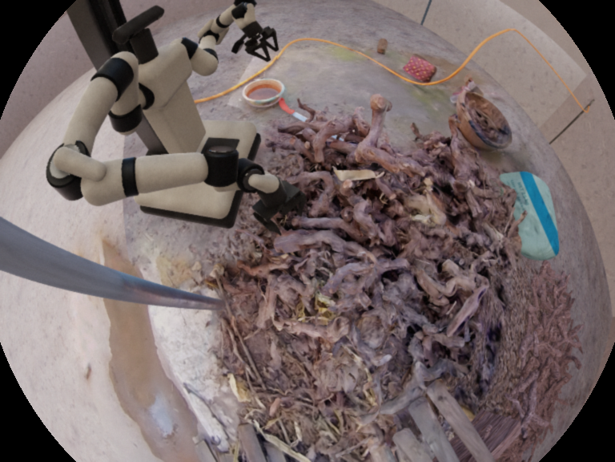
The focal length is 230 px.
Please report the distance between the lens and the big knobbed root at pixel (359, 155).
The big knobbed root at pixel (359, 155) sits about 67.1cm away.
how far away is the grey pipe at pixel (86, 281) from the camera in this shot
Around 16.7cm.
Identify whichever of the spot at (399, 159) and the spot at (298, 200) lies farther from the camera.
That would be the spot at (399, 159).
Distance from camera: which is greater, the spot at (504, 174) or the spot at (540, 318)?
The farther one is the spot at (504, 174).
